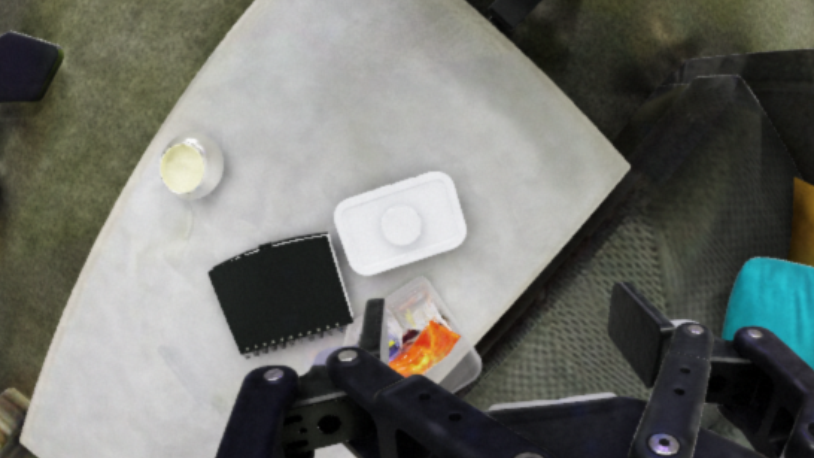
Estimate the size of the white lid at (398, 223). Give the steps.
Physical size ≈ 15.8 cm
Endpoints: (341, 242), (459, 204)
Apparent size = √((459 - 341)² + (242 - 204)²) = 124 px
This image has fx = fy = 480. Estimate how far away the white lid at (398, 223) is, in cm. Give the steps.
Distance = focal length × physical size / apparent size = 480 × 15.8 / 124 = 61.2 cm
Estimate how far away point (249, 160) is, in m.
0.585
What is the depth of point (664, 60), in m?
1.043
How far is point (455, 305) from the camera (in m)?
0.687
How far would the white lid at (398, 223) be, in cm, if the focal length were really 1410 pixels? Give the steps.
Distance = focal length × physical size / apparent size = 1410 × 15.8 / 124 = 179.7 cm
